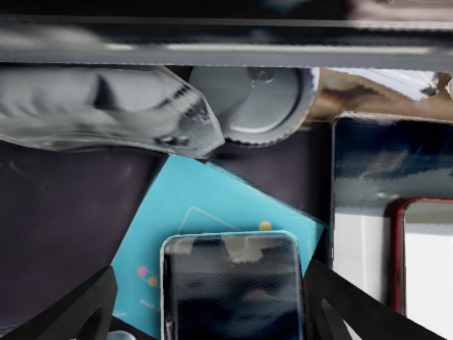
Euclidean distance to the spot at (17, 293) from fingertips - 10.3 cm.
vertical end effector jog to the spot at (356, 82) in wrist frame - Up: 7.1 cm.
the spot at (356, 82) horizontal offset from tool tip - Right: 8.4 cm.
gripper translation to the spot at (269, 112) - Right: 2.9 cm / up: 5.9 cm / forward: 4.6 cm.
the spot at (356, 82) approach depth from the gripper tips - 7.1 cm.
